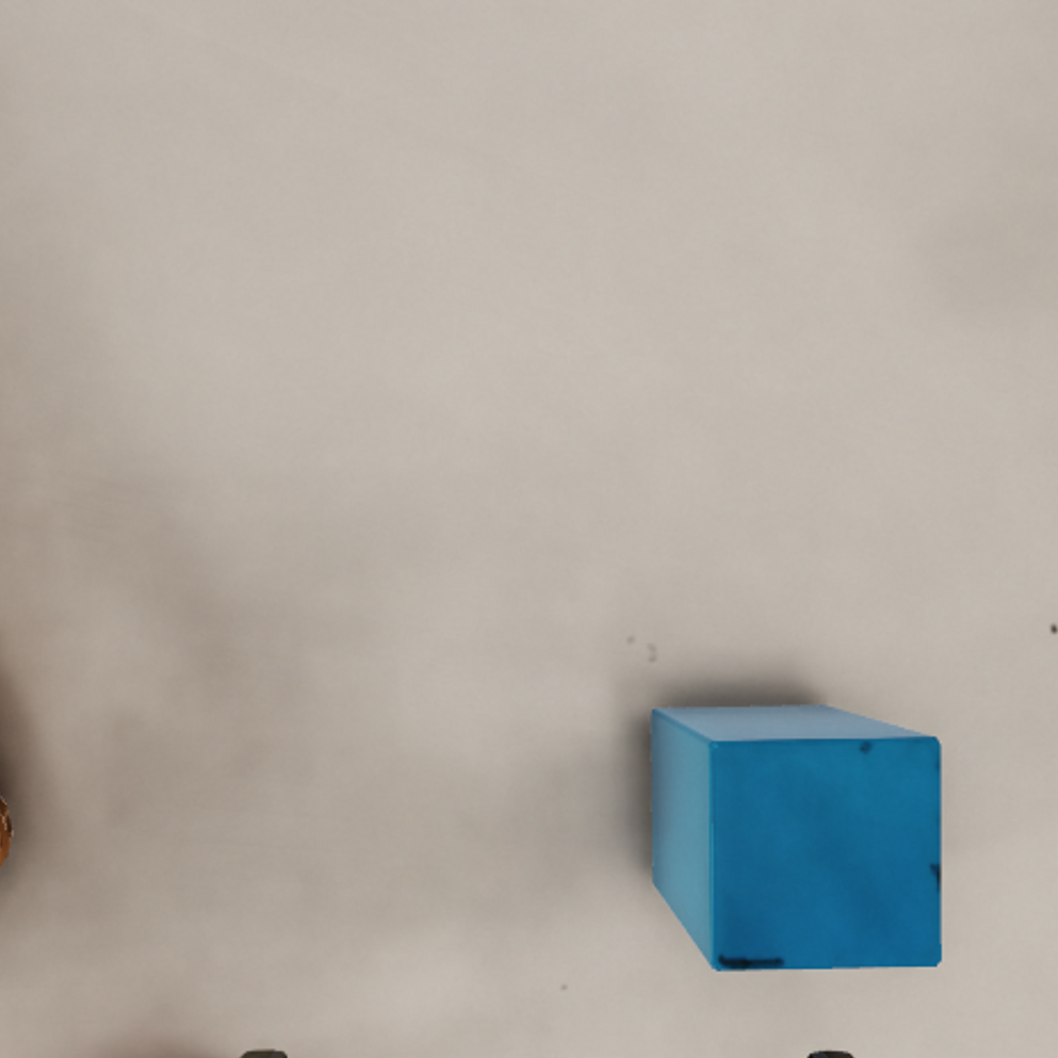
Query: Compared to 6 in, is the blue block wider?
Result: No.
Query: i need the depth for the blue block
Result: About 6 in.
